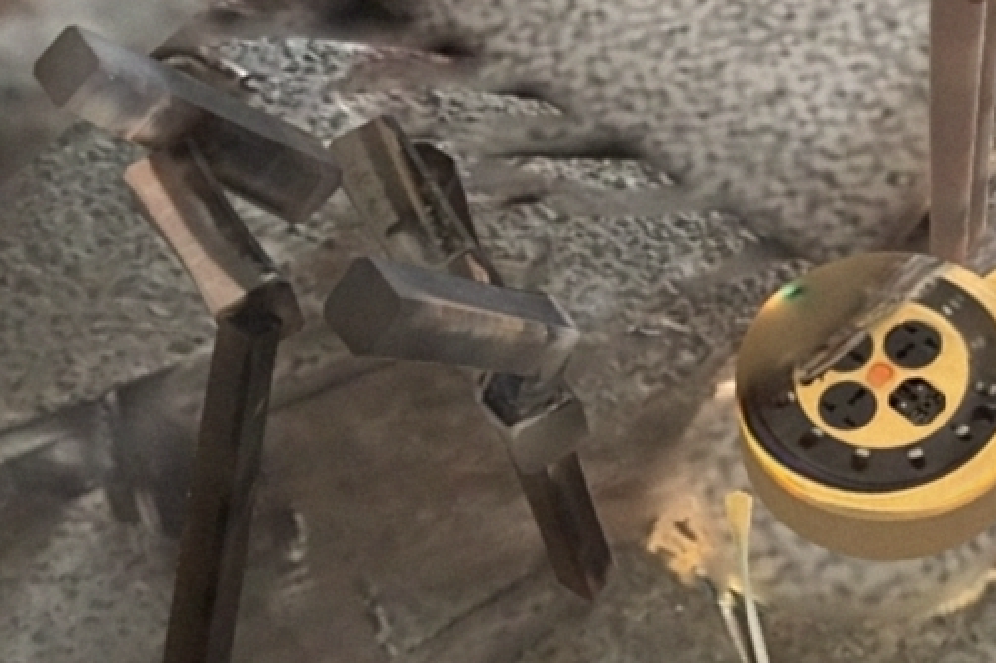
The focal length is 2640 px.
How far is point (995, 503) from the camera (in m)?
2.07
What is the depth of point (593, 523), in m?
1.98
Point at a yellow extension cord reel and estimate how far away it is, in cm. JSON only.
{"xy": [907, 378], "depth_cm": 203.8}
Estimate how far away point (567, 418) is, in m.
1.84
